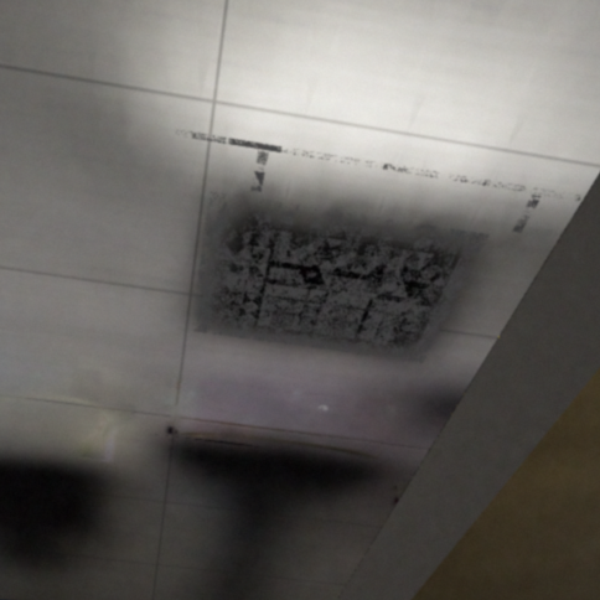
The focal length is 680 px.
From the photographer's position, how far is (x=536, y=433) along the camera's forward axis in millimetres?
1154

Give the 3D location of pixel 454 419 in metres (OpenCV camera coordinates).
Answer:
(0.249, 0.192, 1.129)

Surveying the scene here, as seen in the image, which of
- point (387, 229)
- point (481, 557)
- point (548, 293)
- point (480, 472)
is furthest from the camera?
point (481, 557)

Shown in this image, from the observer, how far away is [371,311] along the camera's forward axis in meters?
0.944

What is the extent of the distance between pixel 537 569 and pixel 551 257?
37.15 inches

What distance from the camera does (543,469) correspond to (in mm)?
1235

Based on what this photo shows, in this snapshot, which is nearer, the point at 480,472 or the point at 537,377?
the point at 537,377

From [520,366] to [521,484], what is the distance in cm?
34.9

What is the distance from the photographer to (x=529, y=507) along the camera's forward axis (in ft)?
4.384

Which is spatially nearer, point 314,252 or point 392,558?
point 314,252

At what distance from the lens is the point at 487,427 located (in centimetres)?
114.3

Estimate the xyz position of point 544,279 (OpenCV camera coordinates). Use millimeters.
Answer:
(316, -27, 896)

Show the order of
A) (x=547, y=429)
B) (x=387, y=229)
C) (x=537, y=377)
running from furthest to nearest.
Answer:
(x=547, y=429), (x=537, y=377), (x=387, y=229)

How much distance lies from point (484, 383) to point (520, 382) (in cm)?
5.3

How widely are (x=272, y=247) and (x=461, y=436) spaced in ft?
1.712

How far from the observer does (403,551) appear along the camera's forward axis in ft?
4.866

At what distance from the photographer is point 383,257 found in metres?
0.870

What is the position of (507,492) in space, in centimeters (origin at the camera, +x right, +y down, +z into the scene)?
(38.2, 35.4, 129.7)

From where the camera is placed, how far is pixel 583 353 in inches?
39.54

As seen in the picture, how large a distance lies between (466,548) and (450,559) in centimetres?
6.1

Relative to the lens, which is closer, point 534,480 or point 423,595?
point 534,480

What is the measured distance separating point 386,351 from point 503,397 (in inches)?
8.62

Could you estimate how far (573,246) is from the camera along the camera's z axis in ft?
2.802
